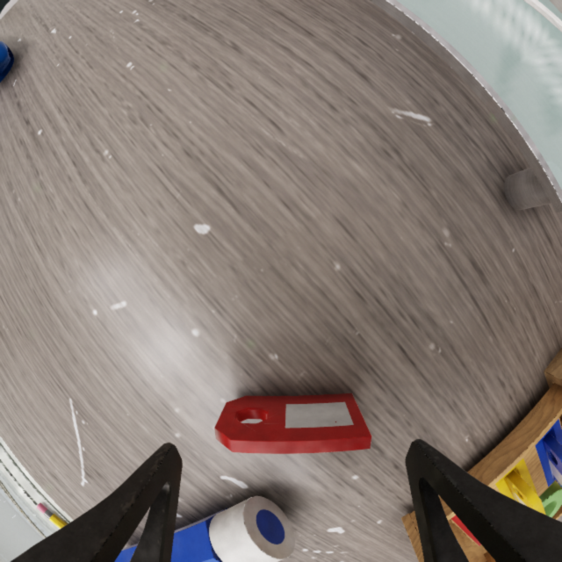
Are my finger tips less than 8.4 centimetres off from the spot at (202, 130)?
no
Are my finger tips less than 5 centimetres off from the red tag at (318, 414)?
yes
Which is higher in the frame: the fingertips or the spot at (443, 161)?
the spot at (443, 161)
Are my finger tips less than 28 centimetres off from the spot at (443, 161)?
yes
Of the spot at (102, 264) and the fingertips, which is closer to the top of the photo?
the spot at (102, 264)
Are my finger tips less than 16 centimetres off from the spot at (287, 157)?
yes
